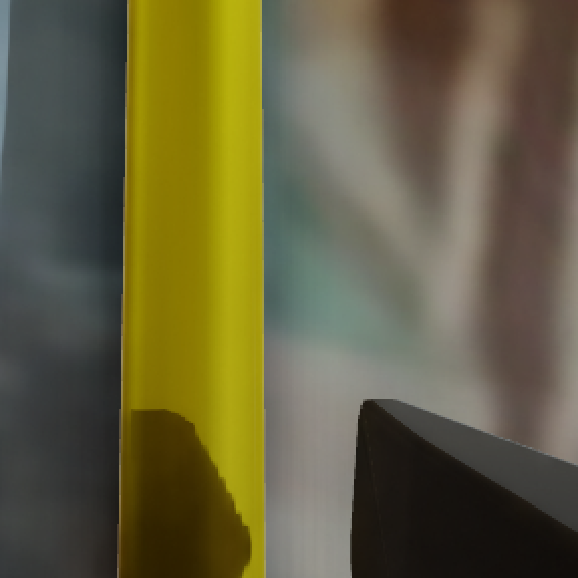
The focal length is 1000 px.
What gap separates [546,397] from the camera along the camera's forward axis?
0.101m

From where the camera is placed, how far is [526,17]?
104 mm

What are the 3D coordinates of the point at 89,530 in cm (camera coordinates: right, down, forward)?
(-1.9, 2.3, 9.6)

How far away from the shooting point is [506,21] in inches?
4.10

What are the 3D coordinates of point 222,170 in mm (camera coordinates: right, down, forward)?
(-6, -11, 88)

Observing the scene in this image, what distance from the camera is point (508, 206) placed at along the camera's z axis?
10.2 cm

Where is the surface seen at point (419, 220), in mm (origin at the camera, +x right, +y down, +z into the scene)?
(13, -7, 102)

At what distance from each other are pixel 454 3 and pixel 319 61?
0.050 feet

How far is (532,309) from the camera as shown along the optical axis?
102 mm

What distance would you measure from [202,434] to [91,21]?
4.5 cm

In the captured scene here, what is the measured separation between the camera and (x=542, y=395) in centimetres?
10.1

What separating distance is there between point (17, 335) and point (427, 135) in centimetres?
4.6

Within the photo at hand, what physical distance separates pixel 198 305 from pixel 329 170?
23 mm

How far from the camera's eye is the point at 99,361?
0.098 m

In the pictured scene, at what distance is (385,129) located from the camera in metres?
0.102

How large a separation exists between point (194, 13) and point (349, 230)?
0.088 feet

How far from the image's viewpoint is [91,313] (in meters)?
0.098
